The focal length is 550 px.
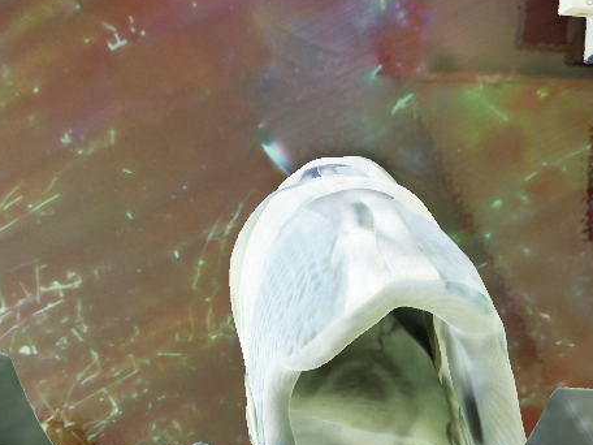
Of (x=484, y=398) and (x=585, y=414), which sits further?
(x=484, y=398)

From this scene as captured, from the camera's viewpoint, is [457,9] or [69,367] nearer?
[457,9]

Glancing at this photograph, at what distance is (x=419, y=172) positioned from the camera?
1.124 feet

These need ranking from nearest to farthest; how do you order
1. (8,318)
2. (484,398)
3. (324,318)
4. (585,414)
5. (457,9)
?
(585,414), (324,318), (484,398), (457,9), (8,318)

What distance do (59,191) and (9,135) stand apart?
49 mm

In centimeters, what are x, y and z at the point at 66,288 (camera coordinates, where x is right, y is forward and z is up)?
(-15.0, 35.7, -4.3)

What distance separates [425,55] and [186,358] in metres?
0.246

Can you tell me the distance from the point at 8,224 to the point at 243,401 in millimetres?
193

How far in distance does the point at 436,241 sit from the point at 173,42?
261 mm

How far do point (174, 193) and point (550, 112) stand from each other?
0.240 meters

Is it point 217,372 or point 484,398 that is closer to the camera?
point 484,398

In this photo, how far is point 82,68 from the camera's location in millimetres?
348

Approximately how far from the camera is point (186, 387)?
0.357m

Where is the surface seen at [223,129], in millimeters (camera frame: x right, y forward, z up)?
(-47, 346, 59)

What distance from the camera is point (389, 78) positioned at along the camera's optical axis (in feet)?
1.115

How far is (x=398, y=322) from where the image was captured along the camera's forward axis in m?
0.196

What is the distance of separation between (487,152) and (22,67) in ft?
0.989

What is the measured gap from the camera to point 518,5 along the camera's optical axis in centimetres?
33.4

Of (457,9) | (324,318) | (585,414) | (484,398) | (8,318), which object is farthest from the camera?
(8,318)

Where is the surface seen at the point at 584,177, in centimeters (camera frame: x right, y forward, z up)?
(17.8, 33.8, 2.8)

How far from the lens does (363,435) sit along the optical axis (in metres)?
0.226

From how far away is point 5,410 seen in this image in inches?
2.00

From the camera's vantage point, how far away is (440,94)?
0.339 m
